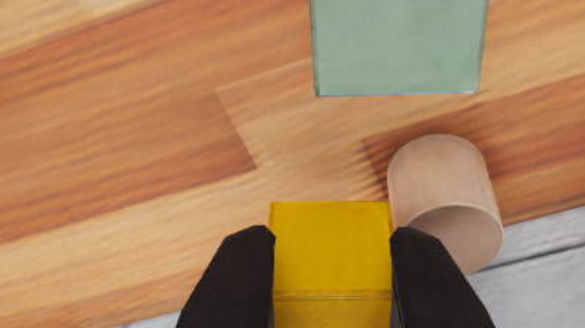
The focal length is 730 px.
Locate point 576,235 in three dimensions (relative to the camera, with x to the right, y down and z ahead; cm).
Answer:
(8.5, 2.1, 21.7)

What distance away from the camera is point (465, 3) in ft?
0.39

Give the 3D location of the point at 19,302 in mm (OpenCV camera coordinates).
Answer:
(-95, 48, 259)

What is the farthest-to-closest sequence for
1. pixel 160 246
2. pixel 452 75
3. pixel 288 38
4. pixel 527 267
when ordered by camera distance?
pixel 160 246, pixel 527 267, pixel 288 38, pixel 452 75

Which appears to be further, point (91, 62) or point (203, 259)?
point (203, 259)

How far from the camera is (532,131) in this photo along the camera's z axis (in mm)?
206

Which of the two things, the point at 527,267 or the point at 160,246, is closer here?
the point at 527,267

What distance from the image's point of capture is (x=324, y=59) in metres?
0.12

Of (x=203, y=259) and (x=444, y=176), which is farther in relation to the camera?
(x=203, y=259)

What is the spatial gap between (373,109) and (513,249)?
0.06 m

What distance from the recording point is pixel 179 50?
19.3 centimetres

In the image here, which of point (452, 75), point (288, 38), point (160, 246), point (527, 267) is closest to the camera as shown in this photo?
point (452, 75)

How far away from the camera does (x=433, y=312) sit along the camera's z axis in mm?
139

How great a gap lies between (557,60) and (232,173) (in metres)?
0.10

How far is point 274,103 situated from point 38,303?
12.0 cm

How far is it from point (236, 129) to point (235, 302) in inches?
2.97

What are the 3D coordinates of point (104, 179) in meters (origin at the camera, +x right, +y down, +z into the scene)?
(-0.056, 0.005, 0.222)

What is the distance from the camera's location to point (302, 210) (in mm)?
172

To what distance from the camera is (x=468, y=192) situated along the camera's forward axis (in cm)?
18.8

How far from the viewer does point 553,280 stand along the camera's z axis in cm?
20.8

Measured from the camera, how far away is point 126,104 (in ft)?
0.67

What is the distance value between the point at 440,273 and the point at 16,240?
5.87 inches

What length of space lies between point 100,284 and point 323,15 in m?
0.16
